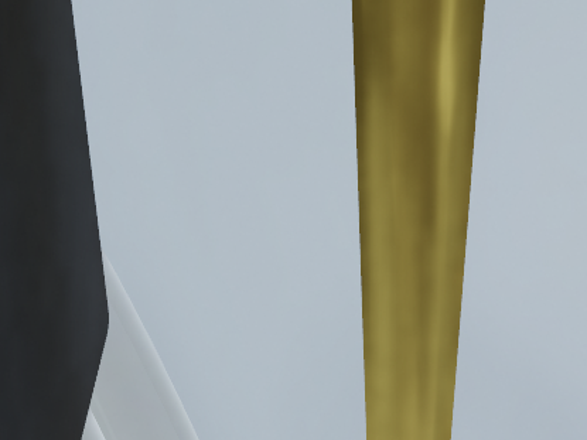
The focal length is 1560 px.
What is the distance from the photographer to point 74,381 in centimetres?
6.8

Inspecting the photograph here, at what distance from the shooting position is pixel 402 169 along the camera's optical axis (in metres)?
0.075

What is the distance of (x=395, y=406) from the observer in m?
0.083

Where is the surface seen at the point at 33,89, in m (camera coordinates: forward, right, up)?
(0.060, -0.010, 0.005)

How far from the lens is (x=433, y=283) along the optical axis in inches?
3.10

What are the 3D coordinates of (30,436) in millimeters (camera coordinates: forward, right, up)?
(60, -10, -8)

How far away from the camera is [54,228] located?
0.064 m

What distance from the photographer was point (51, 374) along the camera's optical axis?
0.208 ft

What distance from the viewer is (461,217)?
77mm

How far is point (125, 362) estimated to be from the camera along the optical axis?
0.134m

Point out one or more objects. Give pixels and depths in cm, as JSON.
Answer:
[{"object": "gold long-handled spoon", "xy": [436, 34], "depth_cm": 7.2}]
